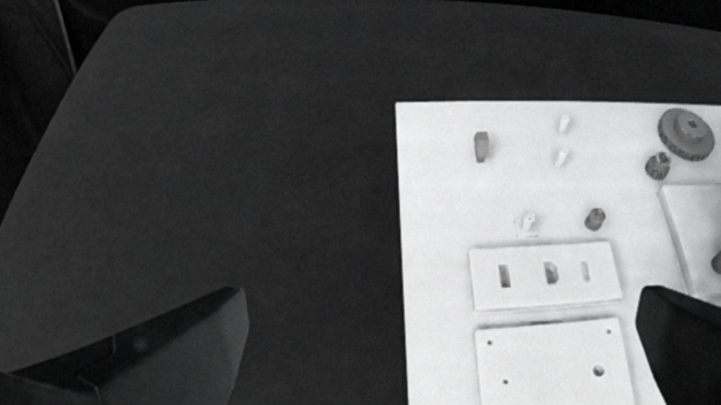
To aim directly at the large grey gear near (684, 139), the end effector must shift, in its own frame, down.
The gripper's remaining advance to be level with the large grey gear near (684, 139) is 14.1in.
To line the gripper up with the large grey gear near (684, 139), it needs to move 10.2in right.
